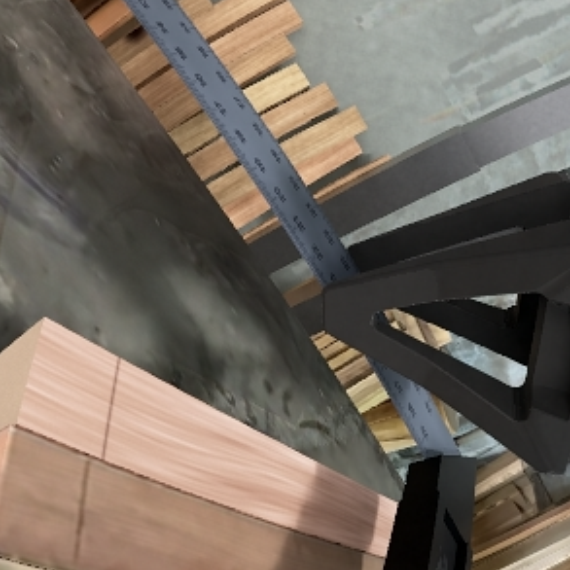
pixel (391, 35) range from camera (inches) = 54.4
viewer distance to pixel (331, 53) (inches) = 57.2
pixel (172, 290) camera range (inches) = 10.5
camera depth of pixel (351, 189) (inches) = 22.8
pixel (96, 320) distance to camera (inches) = 8.6
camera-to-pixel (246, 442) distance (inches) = 5.4
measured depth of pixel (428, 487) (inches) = 5.9
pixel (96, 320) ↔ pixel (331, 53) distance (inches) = 56.3
